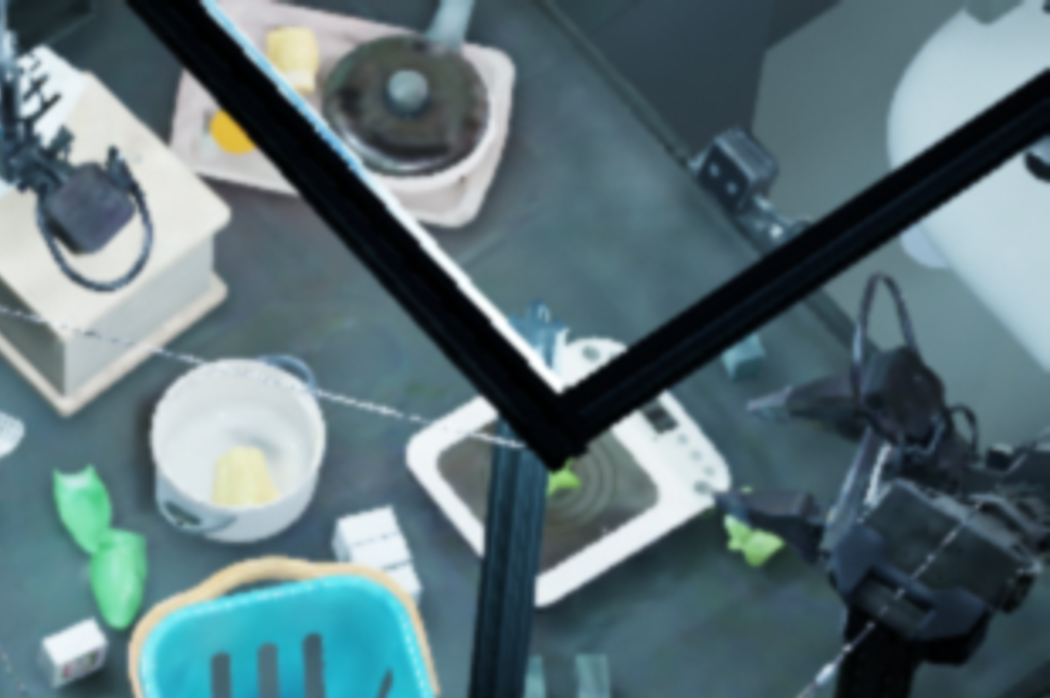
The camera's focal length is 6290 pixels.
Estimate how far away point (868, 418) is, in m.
3.891
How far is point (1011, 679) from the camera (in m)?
4.137
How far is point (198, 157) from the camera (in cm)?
432.4
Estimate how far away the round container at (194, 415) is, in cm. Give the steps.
Physical span ≈ 12.4 cm
Opposite edges: (238, 359), (238, 541)
Span in the image = 541 − 359 = 182 px
Distance = focal length × physical span / span in the image = 6290 × 12.4 / 182 = 428.5 cm
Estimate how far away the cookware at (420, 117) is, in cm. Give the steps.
Physical span ≈ 11.3 cm
Opposite edges: (352, 49), (463, 160)
Span in the image = √((463 − 352)² + (160 − 49)²) = 157 px
Distance = focal length × physical span / span in the image = 6290 × 11.3 / 157 = 452.7 cm
